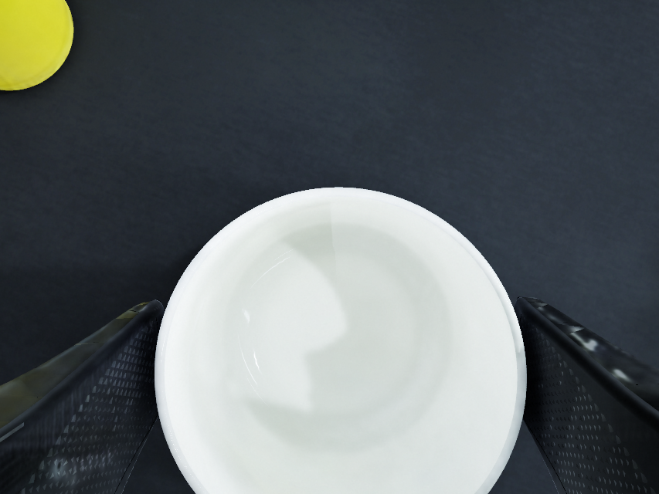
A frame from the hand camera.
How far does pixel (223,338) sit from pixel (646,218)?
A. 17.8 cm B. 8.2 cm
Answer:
A
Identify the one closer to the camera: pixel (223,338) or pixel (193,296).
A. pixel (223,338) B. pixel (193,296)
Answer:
B
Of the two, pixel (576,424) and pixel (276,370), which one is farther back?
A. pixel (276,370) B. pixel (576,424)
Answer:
A
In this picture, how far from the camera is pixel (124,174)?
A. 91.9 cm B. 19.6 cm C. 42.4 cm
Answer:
B
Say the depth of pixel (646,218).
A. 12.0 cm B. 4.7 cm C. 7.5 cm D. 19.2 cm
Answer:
D
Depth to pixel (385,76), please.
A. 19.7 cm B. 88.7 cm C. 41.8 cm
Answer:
A
